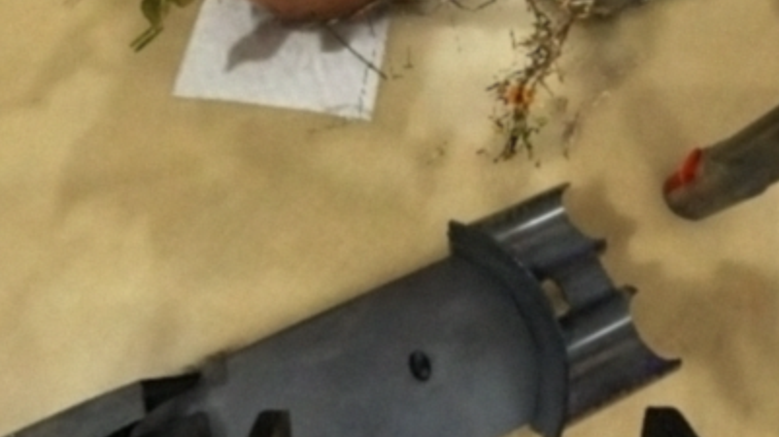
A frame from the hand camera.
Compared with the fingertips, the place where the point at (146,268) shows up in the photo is higher.
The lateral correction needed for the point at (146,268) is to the left.
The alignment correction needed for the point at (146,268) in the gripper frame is 18.2 centimeters to the left and 3.6 centimeters down.
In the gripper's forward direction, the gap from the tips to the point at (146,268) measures 15.3 centimeters.
